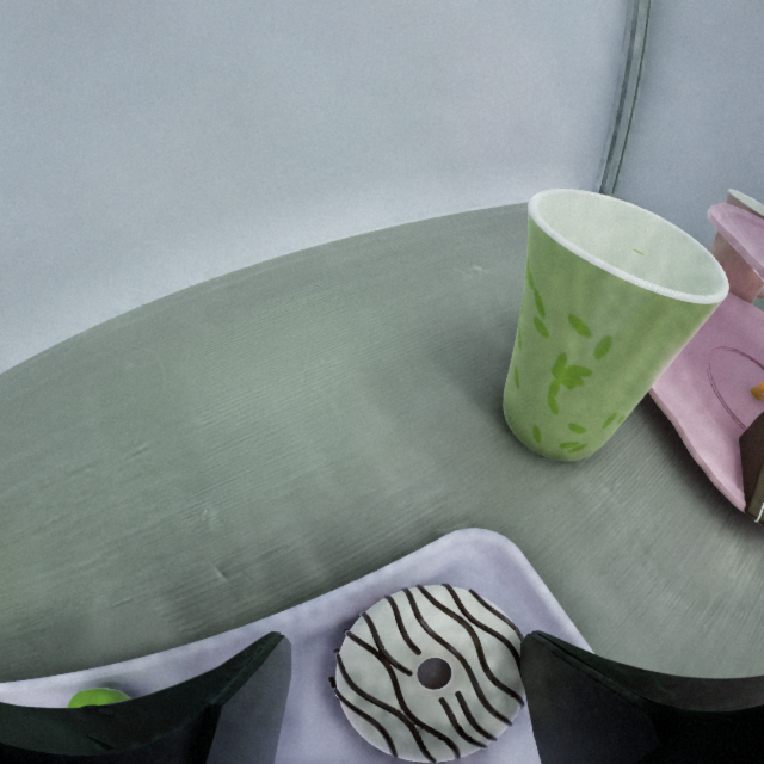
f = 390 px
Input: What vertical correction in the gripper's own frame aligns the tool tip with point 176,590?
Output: down 0.029 meters
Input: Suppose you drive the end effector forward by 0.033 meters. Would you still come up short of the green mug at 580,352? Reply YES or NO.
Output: YES
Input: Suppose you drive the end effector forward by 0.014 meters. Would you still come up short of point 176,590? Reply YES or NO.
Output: YES
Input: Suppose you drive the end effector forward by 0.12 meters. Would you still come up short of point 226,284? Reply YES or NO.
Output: YES
